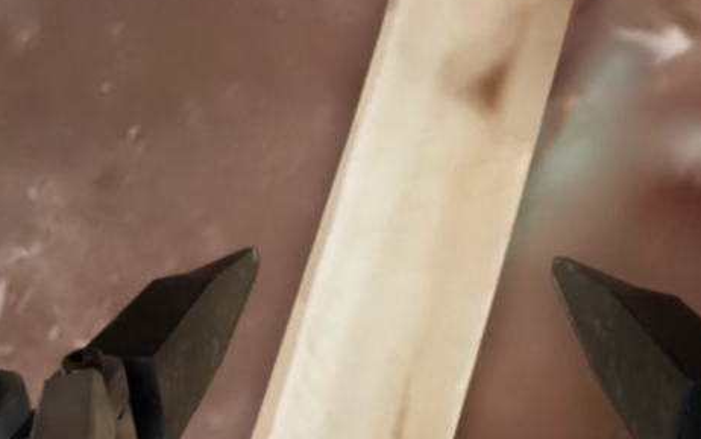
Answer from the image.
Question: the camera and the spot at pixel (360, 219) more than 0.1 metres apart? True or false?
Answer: true

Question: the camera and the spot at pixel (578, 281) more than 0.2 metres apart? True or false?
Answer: false

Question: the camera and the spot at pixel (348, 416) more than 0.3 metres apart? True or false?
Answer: false

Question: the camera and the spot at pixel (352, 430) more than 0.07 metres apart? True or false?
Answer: true

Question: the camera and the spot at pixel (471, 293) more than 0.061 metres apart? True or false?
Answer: true

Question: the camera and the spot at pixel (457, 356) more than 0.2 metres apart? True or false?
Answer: false

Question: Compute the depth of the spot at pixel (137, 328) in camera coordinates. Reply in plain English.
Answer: About 0.083 metres from the camera.

